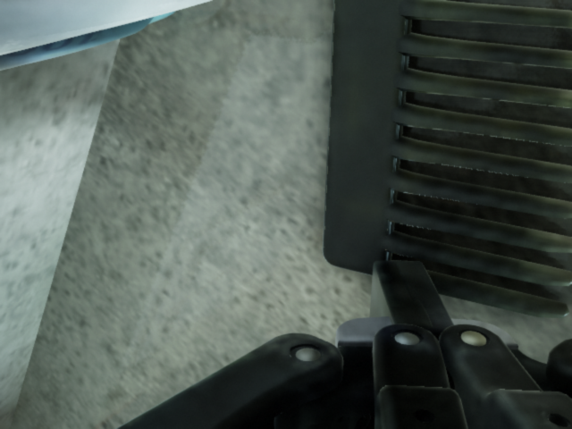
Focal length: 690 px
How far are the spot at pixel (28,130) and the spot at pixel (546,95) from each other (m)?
0.137 m.

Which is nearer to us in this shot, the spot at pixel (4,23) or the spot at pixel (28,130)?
The spot at pixel (4,23).

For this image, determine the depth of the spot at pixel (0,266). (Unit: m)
0.222 m.

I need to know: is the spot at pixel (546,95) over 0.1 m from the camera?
Yes.

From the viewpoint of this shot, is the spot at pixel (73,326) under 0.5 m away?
Yes.

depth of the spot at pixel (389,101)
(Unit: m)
0.163 m.

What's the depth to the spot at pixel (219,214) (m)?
0.206 m.

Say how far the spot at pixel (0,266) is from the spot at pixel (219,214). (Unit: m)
0.076 m.

